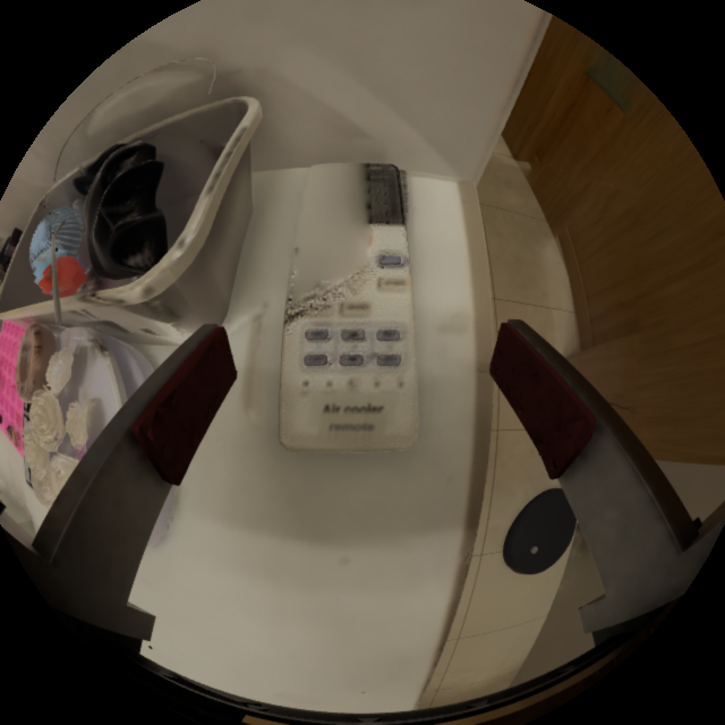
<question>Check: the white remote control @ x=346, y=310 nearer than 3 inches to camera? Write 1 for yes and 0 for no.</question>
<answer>0</answer>
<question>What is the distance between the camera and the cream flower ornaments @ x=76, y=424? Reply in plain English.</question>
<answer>The cream flower ornaments @ x=76, y=424 lie at roughly 2.9 inches from the camera.</answer>
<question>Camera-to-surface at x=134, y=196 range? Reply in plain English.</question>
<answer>The camera is separated from the surface at x=134, y=196 by 2.9 inches.</answer>
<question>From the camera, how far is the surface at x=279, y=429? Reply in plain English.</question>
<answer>Seen from the camera, the surface at x=279, y=429 lies at a depth of 4.0 inches.</answer>
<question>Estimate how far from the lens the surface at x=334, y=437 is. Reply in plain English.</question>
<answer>In this image, the depth of the surface at x=334, y=437 is roughly 4.0 inches.</answer>
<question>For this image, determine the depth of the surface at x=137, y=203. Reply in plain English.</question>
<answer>Looking through the camera, the surface at x=137, y=203 is about 3.0 inches away.</answer>
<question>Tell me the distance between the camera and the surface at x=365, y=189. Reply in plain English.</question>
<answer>The surface at x=365, y=189 appears at a camera distance of 4.8 inches.</answer>
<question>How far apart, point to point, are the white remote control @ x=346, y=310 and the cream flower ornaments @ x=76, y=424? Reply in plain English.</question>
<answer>The real-world distance between the white remote control @ x=346, y=310 and the cream flower ornaments @ x=76, y=424 is approximately 5.5 inches.</answer>
